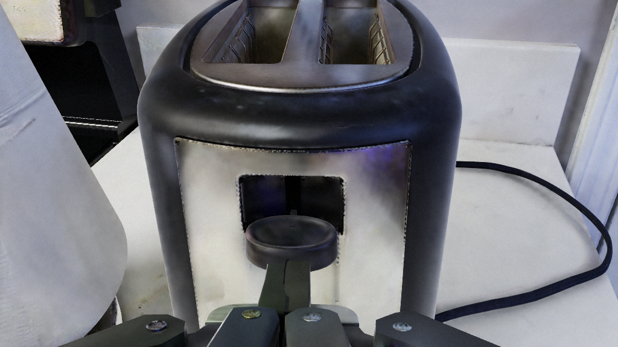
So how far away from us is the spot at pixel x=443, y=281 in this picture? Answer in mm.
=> 373 millimetres
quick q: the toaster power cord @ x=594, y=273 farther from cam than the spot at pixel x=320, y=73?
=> yes
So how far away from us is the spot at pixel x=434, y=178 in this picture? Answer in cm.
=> 20.2 centimetres
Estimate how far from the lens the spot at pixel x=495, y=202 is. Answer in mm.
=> 460 millimetres
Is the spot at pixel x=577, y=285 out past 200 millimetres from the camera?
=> yes
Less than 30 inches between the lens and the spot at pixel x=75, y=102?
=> yes
